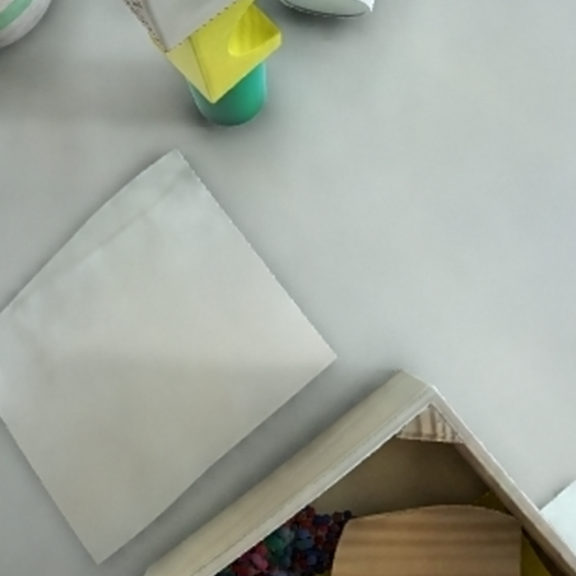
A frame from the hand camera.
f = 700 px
How far does the camera sit from point <404, 197>?

~0.270 metres

What's the camera's distance to the napkin at <116, 388>?

~0.266 metres

distance from camera to point <45, 554>?

~0.266 metres

How far away from the viewer does point <498, 107> sit?

~0.271 metres

How far away does point <474, 352> sit from the point where this was shot?

~0.269 metres

